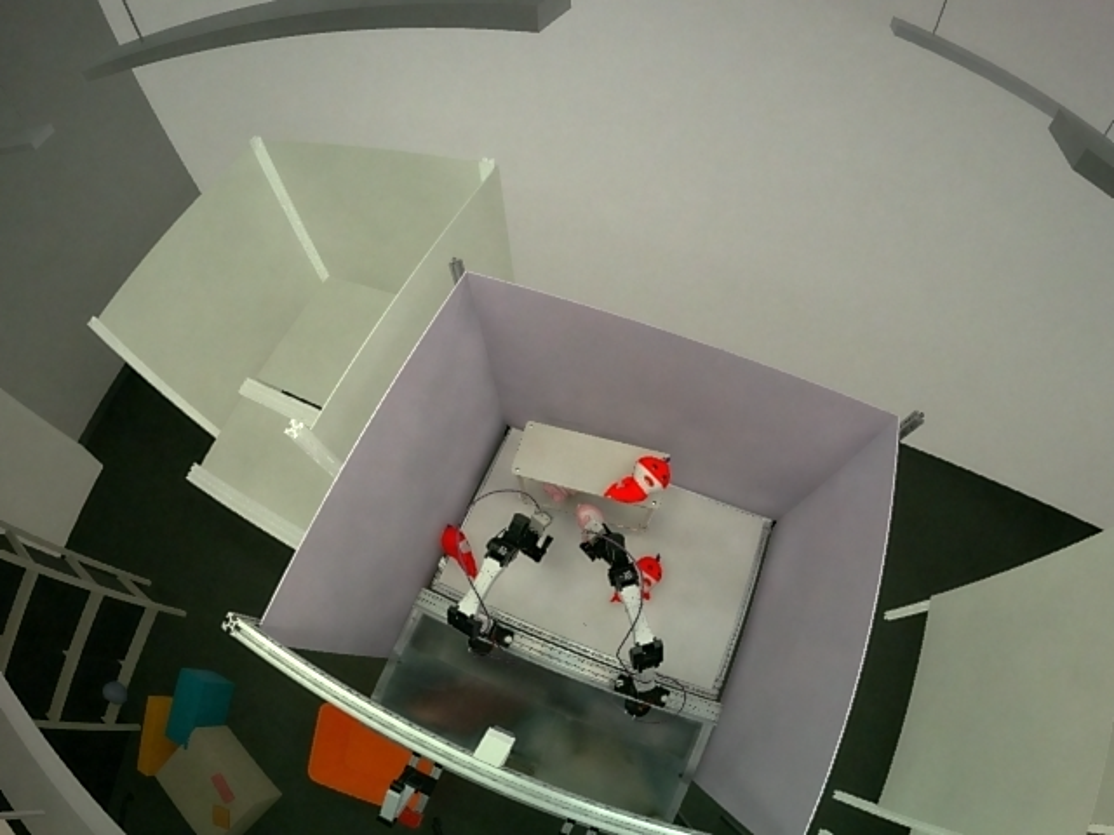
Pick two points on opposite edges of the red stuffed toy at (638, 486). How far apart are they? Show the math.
Physical size ~ 20.7 cm
Edge pixels: (623, 502), (668, 457)
Apparent size = sqrt((668 - 623)**2 + (502 - 457)**2) = 64 px
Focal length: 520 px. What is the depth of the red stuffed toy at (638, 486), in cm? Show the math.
Distance = focal length * physical size / apparent size = 520 * 20.7 / 64 = 168.2 cm
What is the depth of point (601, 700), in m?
1.675
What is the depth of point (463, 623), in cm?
143.8
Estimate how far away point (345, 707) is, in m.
0.819
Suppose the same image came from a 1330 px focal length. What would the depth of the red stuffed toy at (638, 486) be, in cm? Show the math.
Distance = focal length * physical size / apparent size = 1330 * 20.7 / 64 = 430.2 cm
